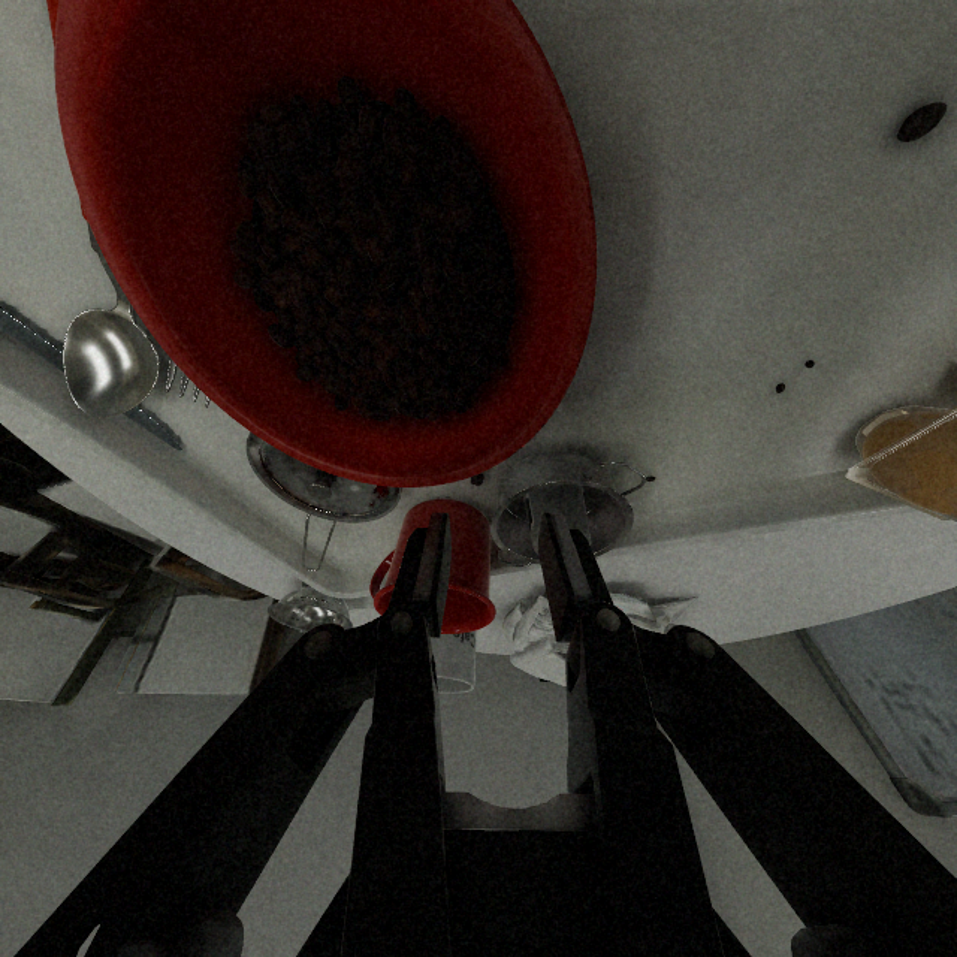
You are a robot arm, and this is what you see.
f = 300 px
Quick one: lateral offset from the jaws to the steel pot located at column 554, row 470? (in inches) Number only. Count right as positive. 1.7
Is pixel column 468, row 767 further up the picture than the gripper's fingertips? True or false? false
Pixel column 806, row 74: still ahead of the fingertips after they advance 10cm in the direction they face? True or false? false
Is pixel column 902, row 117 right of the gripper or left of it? right
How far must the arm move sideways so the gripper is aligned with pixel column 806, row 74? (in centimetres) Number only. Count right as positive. 10.3
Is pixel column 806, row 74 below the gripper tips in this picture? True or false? false
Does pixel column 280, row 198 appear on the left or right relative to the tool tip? left
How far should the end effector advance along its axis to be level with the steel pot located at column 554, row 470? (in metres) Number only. 0.077
